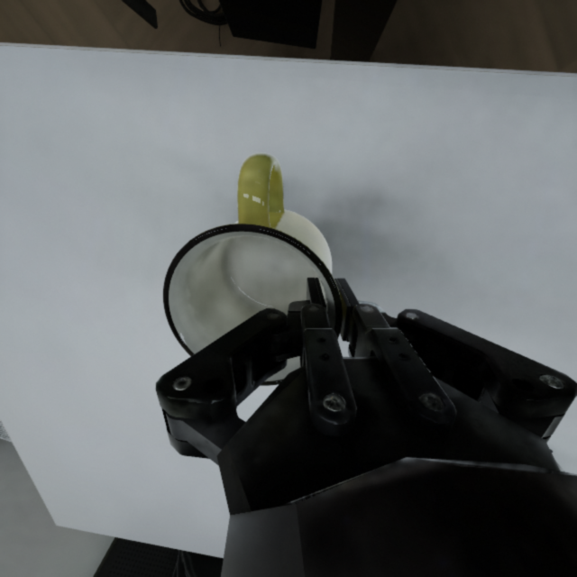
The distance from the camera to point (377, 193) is twenty-three centimetres.
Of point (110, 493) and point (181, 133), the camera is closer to point (181, 133).
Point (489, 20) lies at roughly seventy centimetres from the camera.
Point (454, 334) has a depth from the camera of eleven centimetres.
